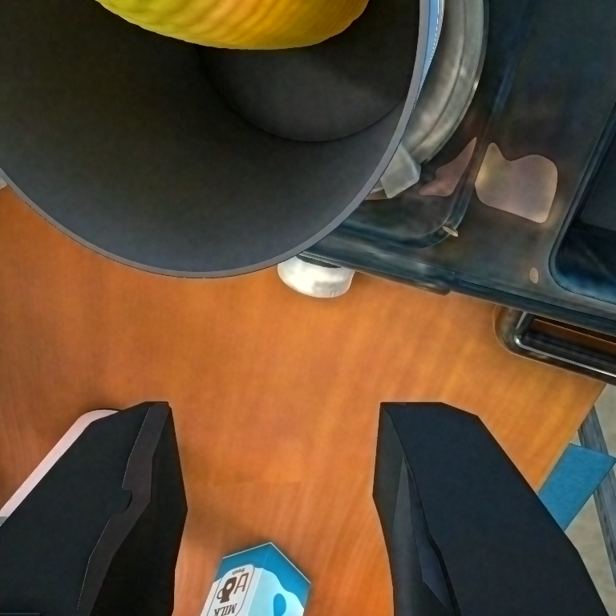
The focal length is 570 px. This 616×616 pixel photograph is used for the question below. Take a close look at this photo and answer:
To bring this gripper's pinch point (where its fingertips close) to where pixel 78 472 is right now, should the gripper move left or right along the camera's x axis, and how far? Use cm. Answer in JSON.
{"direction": "left", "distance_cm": 2.6}

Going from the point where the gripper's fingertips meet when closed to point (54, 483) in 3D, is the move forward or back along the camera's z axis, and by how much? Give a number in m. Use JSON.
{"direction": "back", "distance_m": 0.019}

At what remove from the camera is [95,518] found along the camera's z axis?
0.221 ft

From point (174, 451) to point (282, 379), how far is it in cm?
17.3

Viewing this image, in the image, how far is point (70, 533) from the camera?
0.07 metres

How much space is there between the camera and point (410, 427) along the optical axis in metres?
0.08

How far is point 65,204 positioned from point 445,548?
69 millimetres

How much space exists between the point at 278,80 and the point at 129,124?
48mm

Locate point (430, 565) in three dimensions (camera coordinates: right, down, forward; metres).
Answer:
(0.013, 0.028, 0.061)

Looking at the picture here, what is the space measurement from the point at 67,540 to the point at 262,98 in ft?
0.37

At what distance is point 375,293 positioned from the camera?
226 mm

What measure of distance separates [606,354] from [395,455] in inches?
5.78

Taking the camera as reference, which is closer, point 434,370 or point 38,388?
point 434,370

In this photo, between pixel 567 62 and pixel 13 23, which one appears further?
pixel 567 62

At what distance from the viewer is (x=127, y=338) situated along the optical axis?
0.878ft

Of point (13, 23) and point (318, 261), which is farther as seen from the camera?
point (318, 261)

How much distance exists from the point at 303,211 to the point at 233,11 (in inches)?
1.22

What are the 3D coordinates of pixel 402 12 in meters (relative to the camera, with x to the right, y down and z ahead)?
(0.021, -0.066, 0.129)

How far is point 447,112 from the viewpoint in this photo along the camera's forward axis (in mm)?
142

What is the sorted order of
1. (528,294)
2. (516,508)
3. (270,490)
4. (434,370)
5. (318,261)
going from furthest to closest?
(270,490) → (434,370) → (318,261) → (528,294) → (516,508)

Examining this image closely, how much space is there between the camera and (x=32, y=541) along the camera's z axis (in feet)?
0.21

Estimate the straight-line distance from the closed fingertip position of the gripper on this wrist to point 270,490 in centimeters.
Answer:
21.9

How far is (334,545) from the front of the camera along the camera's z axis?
0.31m

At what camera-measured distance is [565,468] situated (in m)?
0.49

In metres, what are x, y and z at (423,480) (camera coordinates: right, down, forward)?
(0.014, 0.021, 0.070)

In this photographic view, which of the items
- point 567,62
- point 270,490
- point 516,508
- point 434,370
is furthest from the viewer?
point 270,490

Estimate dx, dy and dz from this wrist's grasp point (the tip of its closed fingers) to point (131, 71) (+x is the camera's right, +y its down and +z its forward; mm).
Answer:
(-31, -72, 23)
